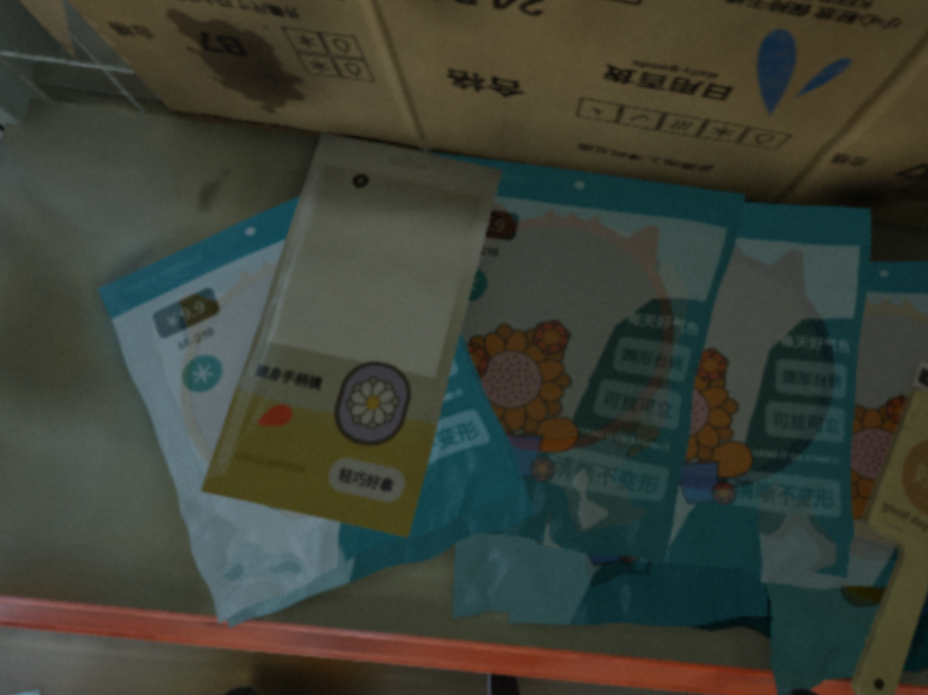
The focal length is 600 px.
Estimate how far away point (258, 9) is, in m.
0.265
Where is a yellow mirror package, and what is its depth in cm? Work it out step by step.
Position in the image: (367, 401)
Edge pixels: (305, 513), (397, 147)
Size in pixels = √((397 - 305)² + (513 - 147)²) = 377 px
Actual size ≈ 22.7 cm
Distance from the camera = focal length × actual size / size in pixels = 600 × 22.7 / 377 = 36.1 cm
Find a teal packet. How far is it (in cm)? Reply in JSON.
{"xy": [816, 648], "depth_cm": 33.8}
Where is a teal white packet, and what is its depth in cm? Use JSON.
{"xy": [176, 319], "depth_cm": 35.0}
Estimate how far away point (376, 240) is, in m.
0.358
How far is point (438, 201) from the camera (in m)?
0.363
